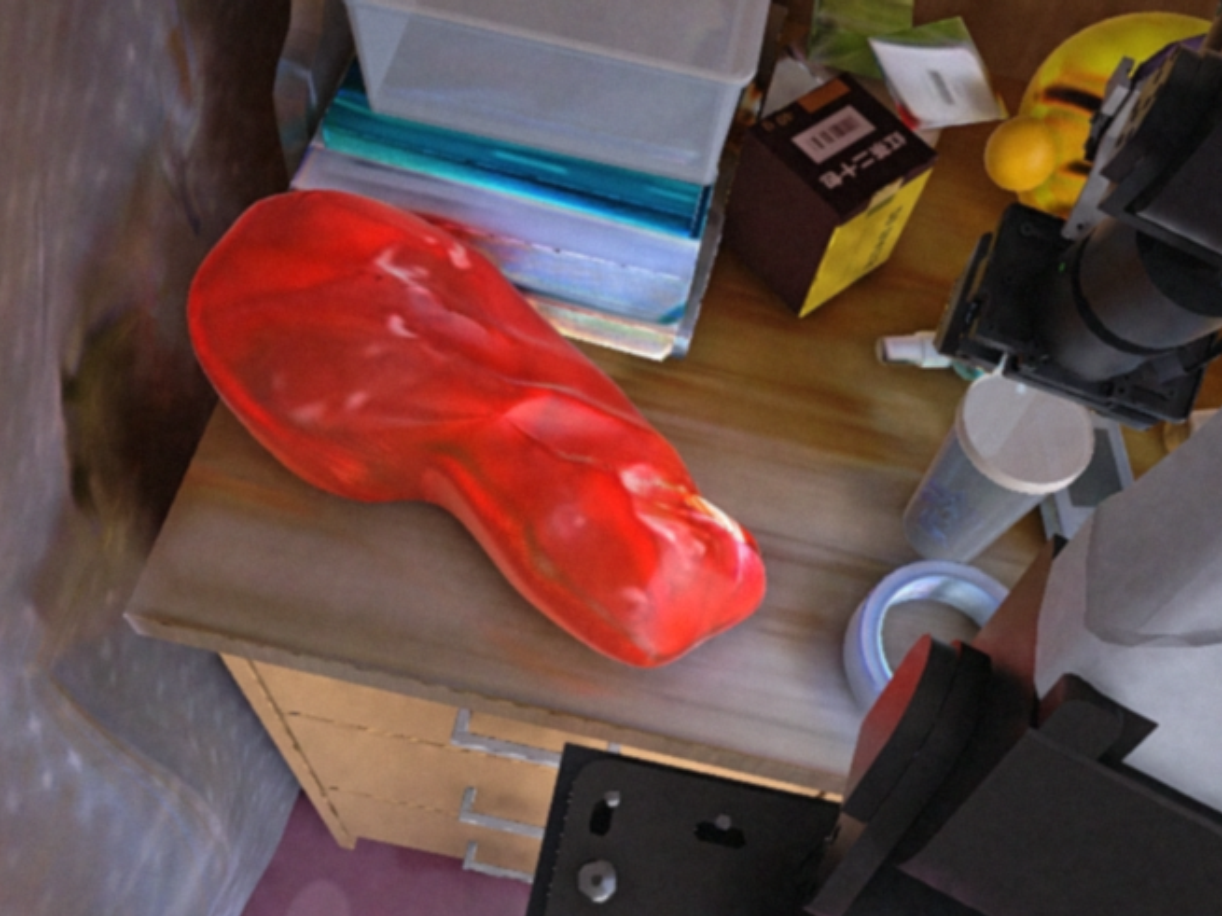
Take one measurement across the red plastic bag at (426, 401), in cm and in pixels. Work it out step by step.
Physical size ≈ 29.3 cm
Edge pixels: (238, 216), (683, 654)
Size in the image = √((683 - 238)² + (654 - 216)²) = 624 px
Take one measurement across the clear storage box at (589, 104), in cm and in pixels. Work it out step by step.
Physical size ≈ 18.1 cm
Edge pixels: (358, 57), (727, 133)
Size in the image = √((727 - 358)² + (133 - 57)²) = 377 px
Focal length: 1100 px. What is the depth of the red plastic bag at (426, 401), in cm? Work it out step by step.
Depth = focal length · physical size / size in the image = 1100 · 29.3 / 624 = 51.7 cm
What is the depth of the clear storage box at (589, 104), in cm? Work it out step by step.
Depth = focal length · physical size / size in the image = 1100 · 18.1 / 377 = 52.8 cm
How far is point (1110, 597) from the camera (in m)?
0.18
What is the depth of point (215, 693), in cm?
82.5
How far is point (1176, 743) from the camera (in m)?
0.18
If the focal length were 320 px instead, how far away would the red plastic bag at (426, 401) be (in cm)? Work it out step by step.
Depth = focal length · physical size / size in the image = 320 · 29.3 / 624 = 15.0 cm
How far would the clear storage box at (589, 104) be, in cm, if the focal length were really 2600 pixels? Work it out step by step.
Depth = focal length · physical size / size in the image = 2600 · 18.1 / 377 = 124.8 cm
